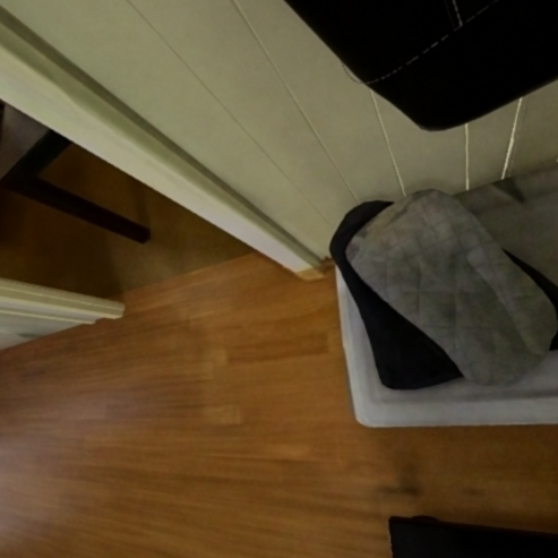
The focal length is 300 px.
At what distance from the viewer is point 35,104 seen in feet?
1.257

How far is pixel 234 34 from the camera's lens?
32.9 centimetres

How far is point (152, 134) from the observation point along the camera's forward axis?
1.394ft

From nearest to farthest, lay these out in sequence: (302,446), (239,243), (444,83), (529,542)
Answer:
(444,83), (529,542), (302,446), (239,243)

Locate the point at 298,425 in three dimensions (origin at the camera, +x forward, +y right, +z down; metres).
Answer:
(0.745, 0.059, 0.394)

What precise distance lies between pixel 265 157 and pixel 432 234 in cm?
27.7

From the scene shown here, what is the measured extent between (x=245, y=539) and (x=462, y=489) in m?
0.582

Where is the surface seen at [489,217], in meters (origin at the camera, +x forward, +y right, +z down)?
(0.509, 0.380, -0.104)

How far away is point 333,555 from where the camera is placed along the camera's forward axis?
60.7 cm

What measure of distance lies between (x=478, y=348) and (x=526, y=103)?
12.96 inches

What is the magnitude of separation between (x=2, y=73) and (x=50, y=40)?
59 millimetres

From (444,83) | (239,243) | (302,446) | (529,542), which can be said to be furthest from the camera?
(239,243)

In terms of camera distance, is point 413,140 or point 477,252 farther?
point 413,140

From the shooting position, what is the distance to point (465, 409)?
43.7 centimetres

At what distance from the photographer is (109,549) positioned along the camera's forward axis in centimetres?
99.2

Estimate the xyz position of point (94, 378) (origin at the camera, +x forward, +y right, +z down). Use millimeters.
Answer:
(1289, -748, 433)

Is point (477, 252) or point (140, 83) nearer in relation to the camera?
point (140, 83)

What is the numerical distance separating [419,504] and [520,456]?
22.4 centimetres

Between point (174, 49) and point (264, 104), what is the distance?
0.341ft

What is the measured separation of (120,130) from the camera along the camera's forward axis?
16.29 inches

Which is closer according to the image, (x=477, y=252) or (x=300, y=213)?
(x=477, y=252)

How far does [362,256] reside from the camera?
491 mm

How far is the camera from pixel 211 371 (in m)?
0.957
